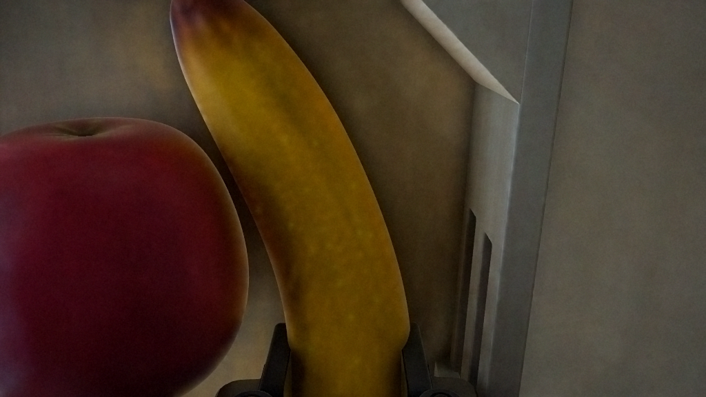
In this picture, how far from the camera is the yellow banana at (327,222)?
around 14.7 centimetres
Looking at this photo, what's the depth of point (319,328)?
around 15.6 centimetres
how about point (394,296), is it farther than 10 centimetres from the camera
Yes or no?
yes
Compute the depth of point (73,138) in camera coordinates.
around 13.0 centimetres
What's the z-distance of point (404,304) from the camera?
around 17.0 centimetres
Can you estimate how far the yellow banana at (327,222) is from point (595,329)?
around 11.7 centimetres
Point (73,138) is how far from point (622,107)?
around 15.9 centimetres
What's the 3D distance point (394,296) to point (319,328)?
around 2.3 centimetres
